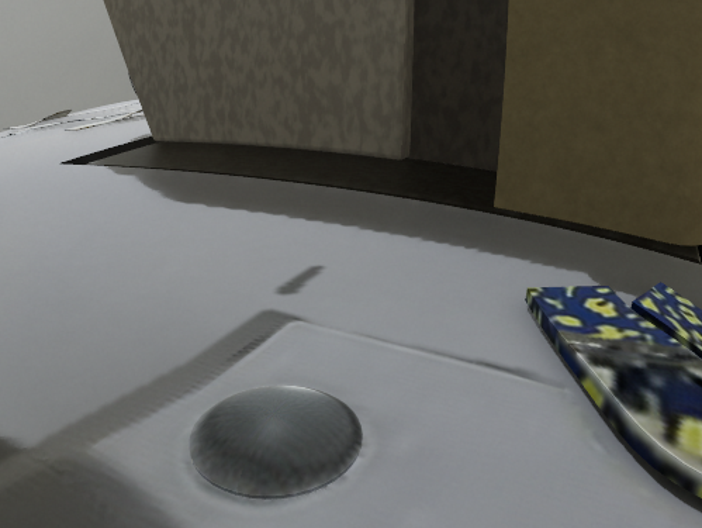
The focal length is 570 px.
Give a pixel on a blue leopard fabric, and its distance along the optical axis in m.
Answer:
[649, 366], 0.086 m

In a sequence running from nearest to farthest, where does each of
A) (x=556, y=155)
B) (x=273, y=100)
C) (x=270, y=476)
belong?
(x=270, y=476) → (x=556, y=155) → (x=273, y=100)

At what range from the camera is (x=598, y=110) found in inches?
6.19

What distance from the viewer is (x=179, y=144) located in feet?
1.00

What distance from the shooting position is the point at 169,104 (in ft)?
0.99

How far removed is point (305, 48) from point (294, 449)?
0.22 metres

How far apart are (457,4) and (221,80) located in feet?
0.41

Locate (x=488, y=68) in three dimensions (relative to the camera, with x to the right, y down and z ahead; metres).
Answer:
(0.056, -0.082, 0.224)

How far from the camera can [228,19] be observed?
0.27m

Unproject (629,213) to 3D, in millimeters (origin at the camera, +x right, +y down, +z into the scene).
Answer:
(86, -18, 163)

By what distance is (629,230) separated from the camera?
6.48 inches

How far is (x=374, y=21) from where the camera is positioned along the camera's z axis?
23.2cm

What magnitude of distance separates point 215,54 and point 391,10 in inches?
3.83

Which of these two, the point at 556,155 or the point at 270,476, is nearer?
the point at 270,476

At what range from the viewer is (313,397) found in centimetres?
8.2

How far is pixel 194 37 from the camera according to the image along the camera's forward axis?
0.911ft

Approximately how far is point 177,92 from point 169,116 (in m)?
0.02

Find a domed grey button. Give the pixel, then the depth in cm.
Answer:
(265, 425), 7.4 cm
